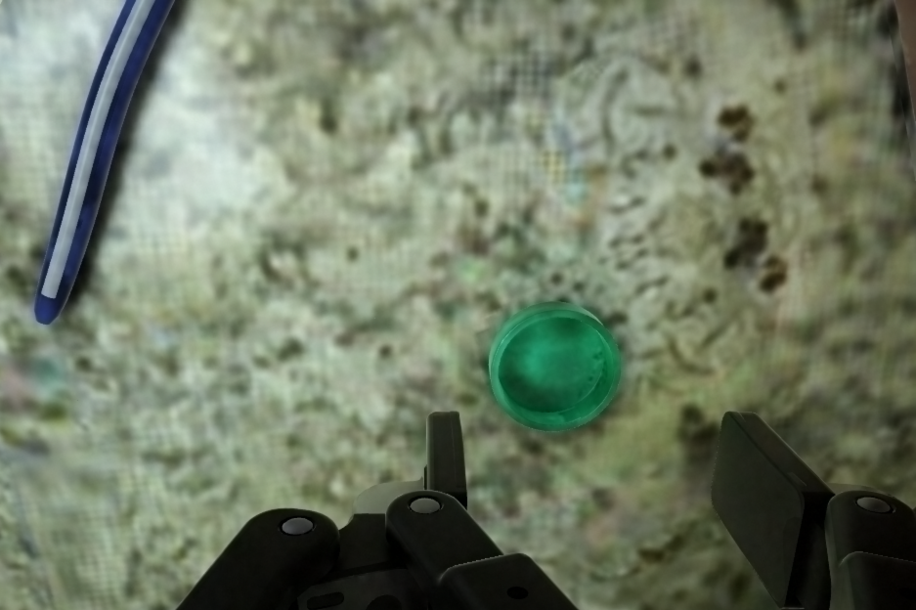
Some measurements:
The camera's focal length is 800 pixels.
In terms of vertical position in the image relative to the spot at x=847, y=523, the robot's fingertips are further up.
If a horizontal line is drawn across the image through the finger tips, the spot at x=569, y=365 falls above it.
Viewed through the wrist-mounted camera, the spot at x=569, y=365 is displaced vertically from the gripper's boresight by 0.1 in up.
